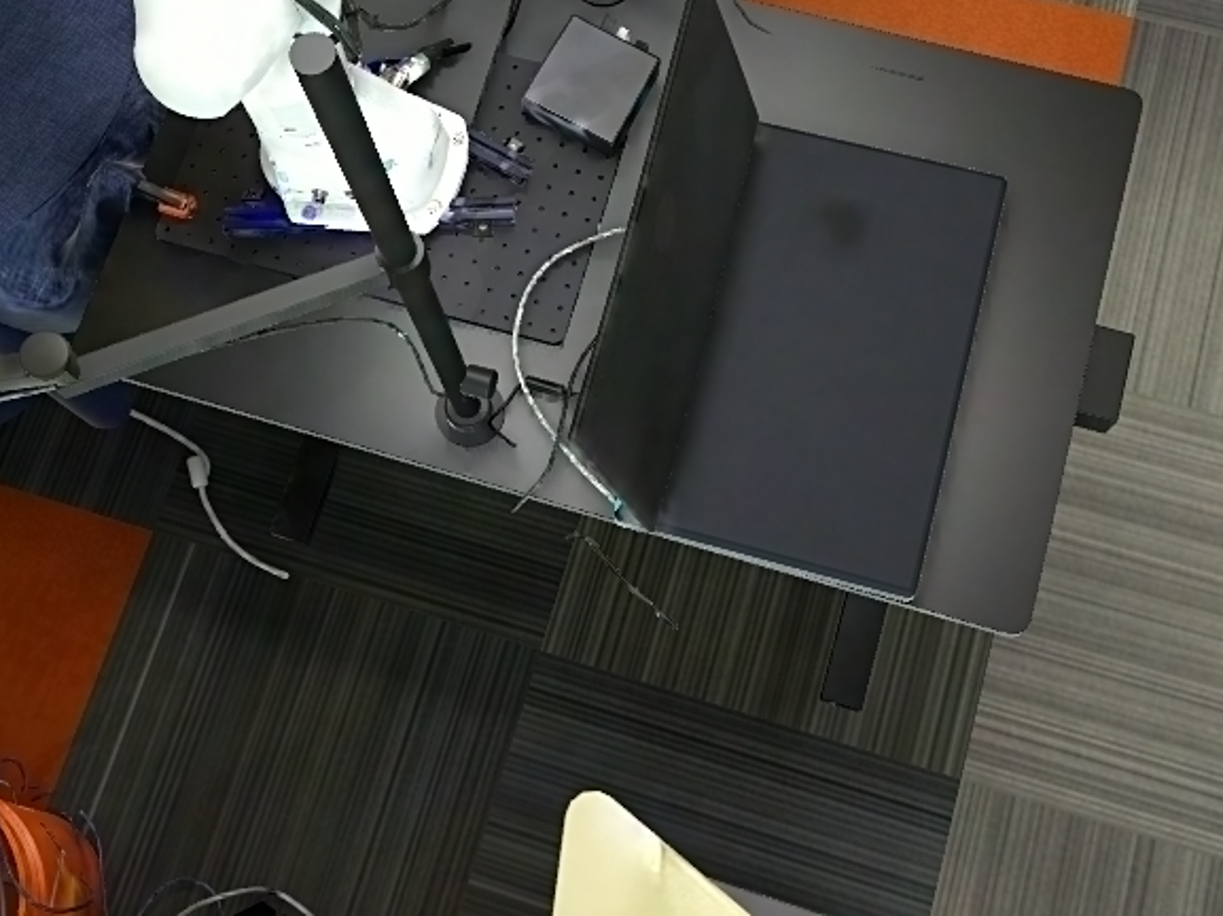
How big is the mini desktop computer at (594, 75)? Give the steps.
Physical size ≈ 11.9 cm
Edge pixels: (564, 133), (616, 36)
Apparent size = √((616 − 564)² + (133 − 36)²) = 110 px
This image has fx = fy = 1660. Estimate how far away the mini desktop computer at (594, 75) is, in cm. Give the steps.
Distance from the camera = focal length × physical size / apparent size = 1660 × 11.9 / 110 = 179.6 cm
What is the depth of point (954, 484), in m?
1.643
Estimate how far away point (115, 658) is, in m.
2.433
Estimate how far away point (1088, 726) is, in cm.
230.2
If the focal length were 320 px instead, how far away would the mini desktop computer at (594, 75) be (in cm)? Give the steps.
Distance from the camera = focal length × physical size / apparent size = 320 × 11.9 / 110 = 34.6 cm
